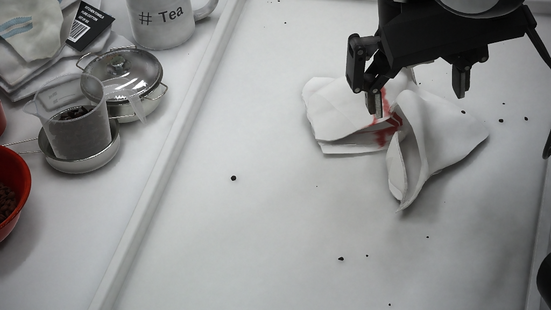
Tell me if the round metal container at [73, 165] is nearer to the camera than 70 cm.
No
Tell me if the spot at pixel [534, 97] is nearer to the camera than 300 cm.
Yes
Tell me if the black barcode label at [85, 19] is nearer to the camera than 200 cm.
Yes
